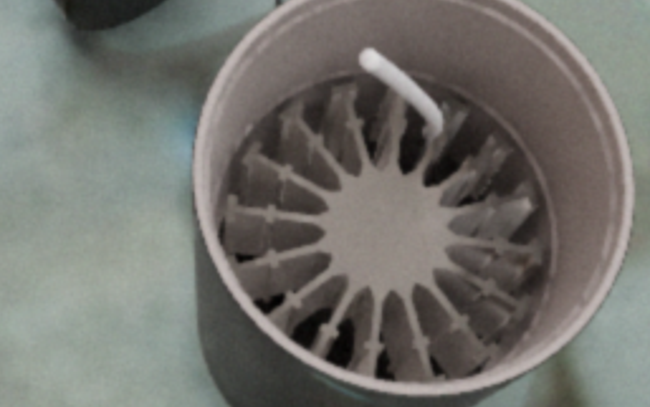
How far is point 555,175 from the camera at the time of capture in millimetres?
306

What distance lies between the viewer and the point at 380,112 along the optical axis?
33.4 centimetres

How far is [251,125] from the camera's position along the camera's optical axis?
12.25 inches

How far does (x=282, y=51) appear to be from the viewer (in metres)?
0.283

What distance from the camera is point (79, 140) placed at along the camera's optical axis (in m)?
0.418

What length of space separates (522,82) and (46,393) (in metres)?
0.191

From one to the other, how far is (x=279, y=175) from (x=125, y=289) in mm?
117

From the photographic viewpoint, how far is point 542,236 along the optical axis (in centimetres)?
32.0

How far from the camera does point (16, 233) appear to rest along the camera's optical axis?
0.408 meters

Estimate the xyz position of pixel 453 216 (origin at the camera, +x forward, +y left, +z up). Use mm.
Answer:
(309, -33, -3)

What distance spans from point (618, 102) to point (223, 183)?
0.613 feet

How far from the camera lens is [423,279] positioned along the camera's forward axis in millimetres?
303

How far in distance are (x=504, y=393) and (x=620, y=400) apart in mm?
40

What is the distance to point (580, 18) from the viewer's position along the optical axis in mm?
449

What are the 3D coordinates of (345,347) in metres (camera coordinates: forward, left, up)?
(0.342, -0.006, -0.040)

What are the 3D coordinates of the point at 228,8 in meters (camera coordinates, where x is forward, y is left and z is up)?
(0.437, 0.035, 0.070)
